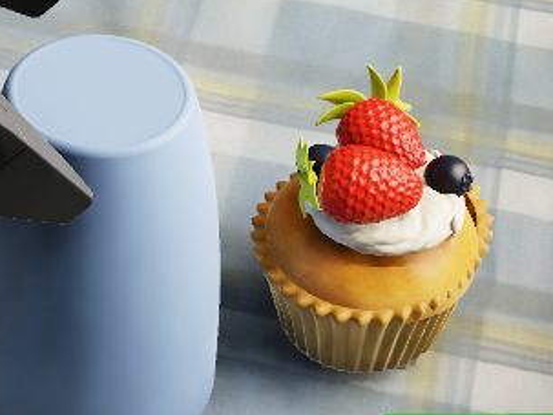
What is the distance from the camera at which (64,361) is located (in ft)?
2.224

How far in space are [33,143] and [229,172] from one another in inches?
8.03

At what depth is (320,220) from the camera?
0.713 m

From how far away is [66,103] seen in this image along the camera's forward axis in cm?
65.8

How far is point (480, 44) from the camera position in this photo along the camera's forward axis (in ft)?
2.842

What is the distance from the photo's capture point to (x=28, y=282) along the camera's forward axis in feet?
2.186

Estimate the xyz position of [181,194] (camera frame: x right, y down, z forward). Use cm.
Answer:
(-2.5, -0.3, 66.1)

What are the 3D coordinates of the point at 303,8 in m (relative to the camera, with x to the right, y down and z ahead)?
(0.010, -0.070, 0.873)

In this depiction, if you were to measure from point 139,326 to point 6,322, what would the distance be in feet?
0.121

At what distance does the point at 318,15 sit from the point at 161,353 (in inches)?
8.62

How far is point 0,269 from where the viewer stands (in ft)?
2.199

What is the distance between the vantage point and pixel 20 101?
2.154 ft

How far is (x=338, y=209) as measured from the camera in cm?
70.0

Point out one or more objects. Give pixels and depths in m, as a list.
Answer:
- strawberry cupcake (378, 245): 0.707 m
